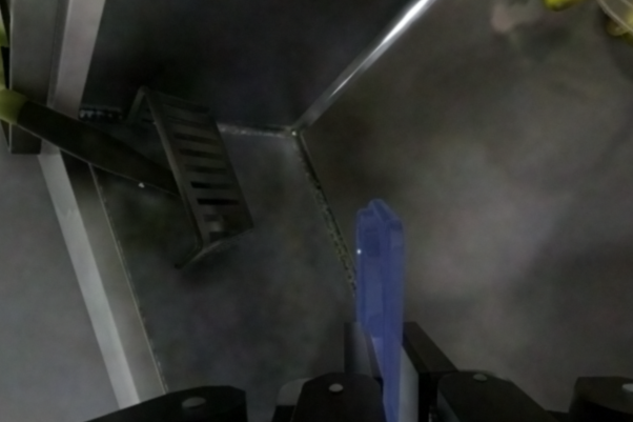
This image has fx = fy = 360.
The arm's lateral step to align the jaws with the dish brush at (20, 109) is 22.6 centimetres to the left.
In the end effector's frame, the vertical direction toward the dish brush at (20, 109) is up.
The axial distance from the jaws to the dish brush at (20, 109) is 15.1 centimetres.
